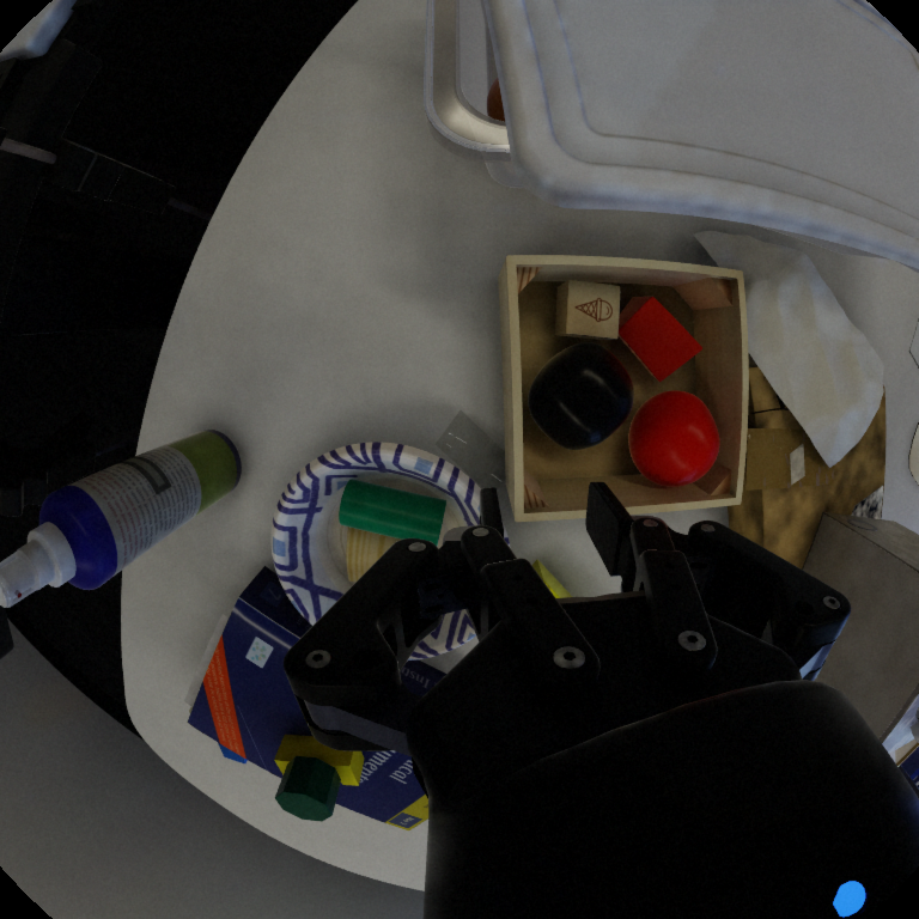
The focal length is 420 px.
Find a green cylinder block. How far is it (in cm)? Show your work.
Location: (419, 509)
Opposite edges: (341, 501), (442, 523)
Apparent span = sqrt((442 - 341)^2 + (523 - 501)^2) = 103 px
Real span ≈ 5.9 cm
Distance = focal length * real span / apparent span = 420 * 5.9 / 103 = 24.1 cm
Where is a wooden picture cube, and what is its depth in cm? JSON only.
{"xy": [596, 308], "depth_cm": 20.3}
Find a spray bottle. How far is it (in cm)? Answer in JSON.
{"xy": [92, 510], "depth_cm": 13.4}
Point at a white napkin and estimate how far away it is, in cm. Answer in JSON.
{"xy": [847, 377], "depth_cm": 17.6}
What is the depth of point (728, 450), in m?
0.209
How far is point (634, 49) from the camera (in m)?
0.097
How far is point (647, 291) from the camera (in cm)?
22.6
